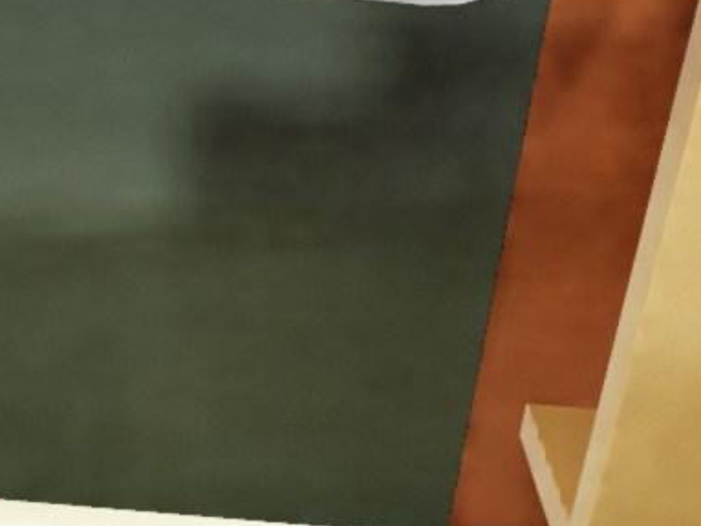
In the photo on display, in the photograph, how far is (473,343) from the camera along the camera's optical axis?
0.505 metres

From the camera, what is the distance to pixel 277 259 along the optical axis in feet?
1.587

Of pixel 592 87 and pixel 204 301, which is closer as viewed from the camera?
pixel 592 87

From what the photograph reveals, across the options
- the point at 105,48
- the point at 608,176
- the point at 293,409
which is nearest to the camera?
the point at 105,48

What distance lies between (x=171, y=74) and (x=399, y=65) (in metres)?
0.091

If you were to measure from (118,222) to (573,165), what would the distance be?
193mm

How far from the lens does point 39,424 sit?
1.683ft

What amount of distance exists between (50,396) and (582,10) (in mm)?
285

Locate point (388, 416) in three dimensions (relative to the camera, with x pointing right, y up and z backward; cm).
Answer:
(1.8, -7.1, -51.9)

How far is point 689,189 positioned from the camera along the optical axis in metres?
0.323

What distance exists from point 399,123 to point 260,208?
6.8cm

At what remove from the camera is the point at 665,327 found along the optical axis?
341 mm

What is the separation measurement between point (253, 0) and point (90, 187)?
4.10 inches

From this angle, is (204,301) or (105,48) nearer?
(105,48)

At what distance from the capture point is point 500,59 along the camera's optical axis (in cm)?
45.2

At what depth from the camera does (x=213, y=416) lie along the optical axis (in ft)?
1.690

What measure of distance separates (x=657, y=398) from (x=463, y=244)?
0.149 meters

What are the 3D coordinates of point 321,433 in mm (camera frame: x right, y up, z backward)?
(-14, -79, -521)

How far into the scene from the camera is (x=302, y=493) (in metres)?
0.535

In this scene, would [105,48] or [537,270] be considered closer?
[105,48]

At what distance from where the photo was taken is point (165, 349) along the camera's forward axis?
0.500 meters

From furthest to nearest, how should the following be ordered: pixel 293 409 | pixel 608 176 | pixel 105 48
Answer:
1. pixel 293 409
2. pixel 608 176
3. pixel 105 48

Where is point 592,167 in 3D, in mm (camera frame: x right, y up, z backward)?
(100, 40, -475)
